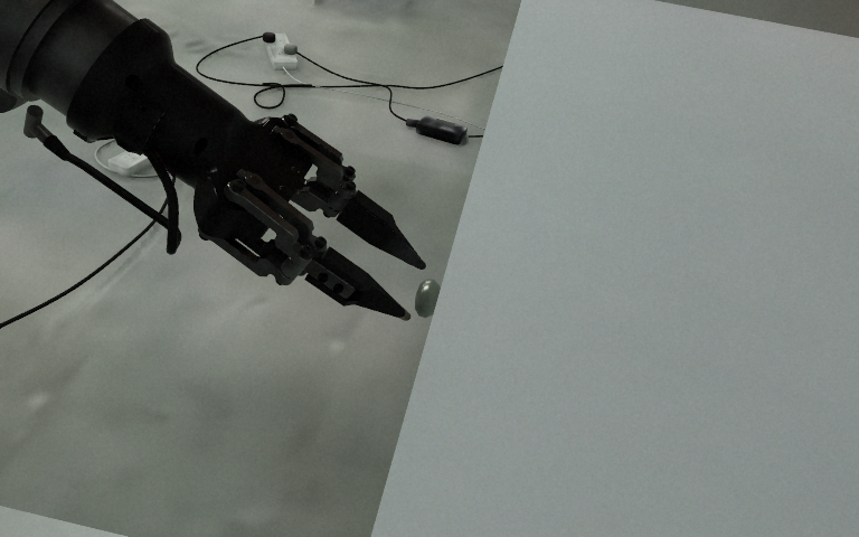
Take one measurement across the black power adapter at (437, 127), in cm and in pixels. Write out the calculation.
Actual span ≈ 17.4 cm
Opposite edges: (406, 119), (465, 136)
Apparent span = √((465 - 406)² + (136 - 119)²) = 61 px
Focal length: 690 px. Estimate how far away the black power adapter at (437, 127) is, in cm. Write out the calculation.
Distance from the camera = focal length × actual span / apparent span = 690 × 17.4 / 61 = 196.8 cm
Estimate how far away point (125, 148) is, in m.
0.354
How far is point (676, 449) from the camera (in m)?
0.166
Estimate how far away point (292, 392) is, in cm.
114.4
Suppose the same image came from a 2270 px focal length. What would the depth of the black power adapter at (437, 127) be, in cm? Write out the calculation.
Distance from the camera = focal length × actual span / apparent span = 2270 × 17.4 / 61 = 647.5 cm
